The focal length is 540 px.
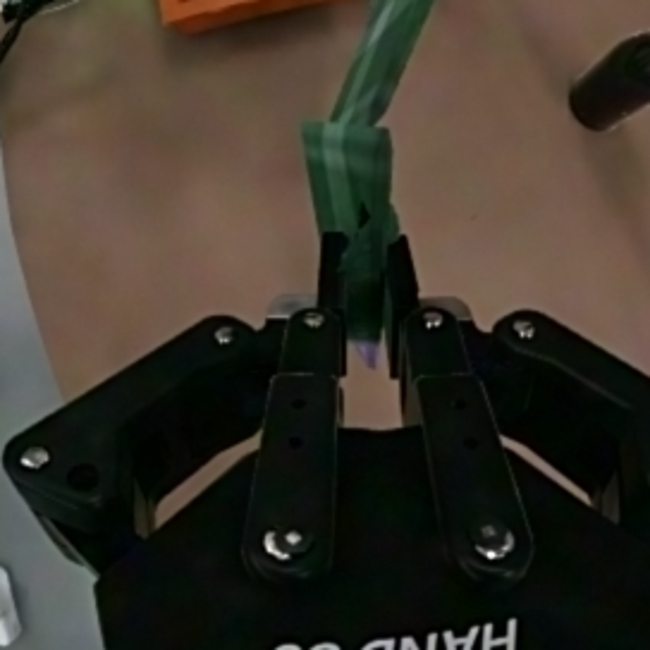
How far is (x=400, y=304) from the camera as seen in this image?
124mm

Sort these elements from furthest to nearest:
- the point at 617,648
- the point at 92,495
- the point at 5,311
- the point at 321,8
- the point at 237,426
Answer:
the point at 5,311 > the point at 321,8 > the point at 237,426 > the point at 92,495 > the point at 617,648

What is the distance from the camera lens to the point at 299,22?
23.97 inches

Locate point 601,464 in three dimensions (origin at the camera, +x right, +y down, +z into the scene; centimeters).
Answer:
(5.6, 3.2, 10.0)

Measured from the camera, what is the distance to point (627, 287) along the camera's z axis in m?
0.638

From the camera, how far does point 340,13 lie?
61.1 cm

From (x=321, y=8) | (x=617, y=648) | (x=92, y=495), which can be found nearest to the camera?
(x=617, y=648)

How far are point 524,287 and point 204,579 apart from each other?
625mm

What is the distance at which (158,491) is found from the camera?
105mm

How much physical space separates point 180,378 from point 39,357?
4.672ft

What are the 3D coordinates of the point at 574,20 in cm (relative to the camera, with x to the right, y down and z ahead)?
(36.8, -42.5, 62.4)

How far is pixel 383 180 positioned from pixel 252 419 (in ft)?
0.207

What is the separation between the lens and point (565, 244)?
0.632m

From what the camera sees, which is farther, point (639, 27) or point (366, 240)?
point (639, 27)

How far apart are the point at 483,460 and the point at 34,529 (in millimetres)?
1621

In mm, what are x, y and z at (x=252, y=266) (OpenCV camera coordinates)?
(-85, -67, 616)

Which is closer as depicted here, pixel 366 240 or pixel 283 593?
pixel 283 593

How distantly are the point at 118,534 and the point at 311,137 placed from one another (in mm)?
122

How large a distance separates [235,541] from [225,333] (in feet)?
0.154

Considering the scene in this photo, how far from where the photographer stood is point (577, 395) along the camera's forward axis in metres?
0.096

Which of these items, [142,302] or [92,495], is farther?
[142,302]

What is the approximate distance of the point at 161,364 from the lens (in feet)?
0.335

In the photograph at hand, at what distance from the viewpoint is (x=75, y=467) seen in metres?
0.081
